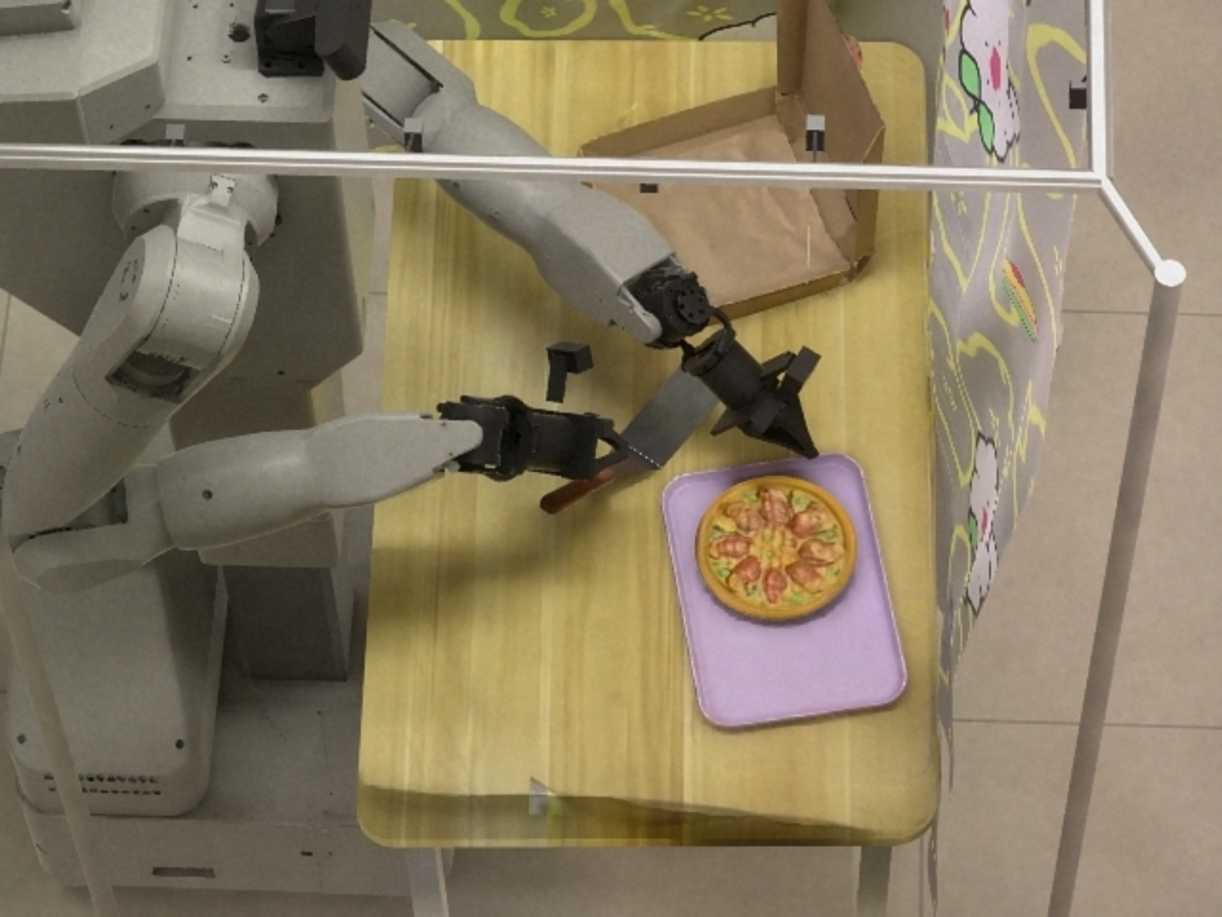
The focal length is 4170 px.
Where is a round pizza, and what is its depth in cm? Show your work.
Pixel: (772, 528)
Edges: (695, 547), (857, 547)
Size in the image = 857 - 695 = 162 px
Actual size ≈ 17.1 cm
Depth = focal length · actual size / size in the image = 4170 · 17.1 / 162 = 440.2 cm
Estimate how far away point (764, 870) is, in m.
5.03
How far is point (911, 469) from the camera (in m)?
4.46
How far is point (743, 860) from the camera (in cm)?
503.9
